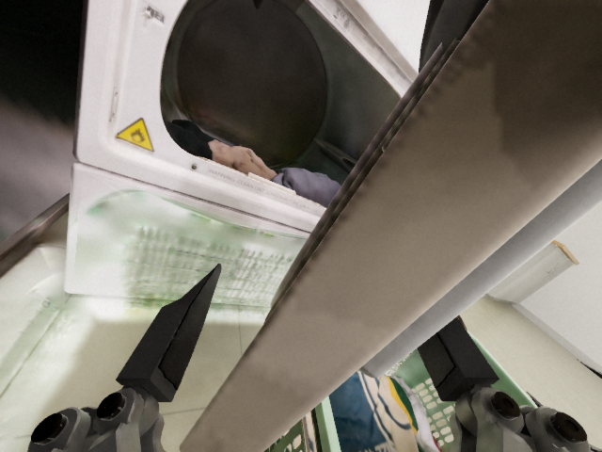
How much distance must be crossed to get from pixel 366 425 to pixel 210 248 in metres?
0.55

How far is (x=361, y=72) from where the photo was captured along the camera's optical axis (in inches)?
27.99

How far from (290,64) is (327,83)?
0.18 meters

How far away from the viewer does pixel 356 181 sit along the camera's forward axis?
0.08 m

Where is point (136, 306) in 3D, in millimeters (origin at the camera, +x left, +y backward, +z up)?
(408, -514, -200)

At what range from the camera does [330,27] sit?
2.369 feet

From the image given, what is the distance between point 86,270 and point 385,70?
0.73 meters

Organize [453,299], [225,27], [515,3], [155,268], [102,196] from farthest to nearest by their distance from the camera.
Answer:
[225,27] → [155,268] → [102,196] → [453,299] → [515,3]

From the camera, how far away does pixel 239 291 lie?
60.8 centimetres

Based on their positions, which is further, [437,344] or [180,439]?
[180,439]

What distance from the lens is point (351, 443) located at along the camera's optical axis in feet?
1.39

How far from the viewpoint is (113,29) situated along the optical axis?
26.3 cm

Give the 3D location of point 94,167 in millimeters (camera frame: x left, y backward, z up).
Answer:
(342, -343, 97)

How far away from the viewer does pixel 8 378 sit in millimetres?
336

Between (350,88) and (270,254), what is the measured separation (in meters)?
0.71

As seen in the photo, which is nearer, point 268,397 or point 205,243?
point 268,397

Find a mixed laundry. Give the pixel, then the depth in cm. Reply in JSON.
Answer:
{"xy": [425, 437], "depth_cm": 50.7}

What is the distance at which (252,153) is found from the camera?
0.51 meters
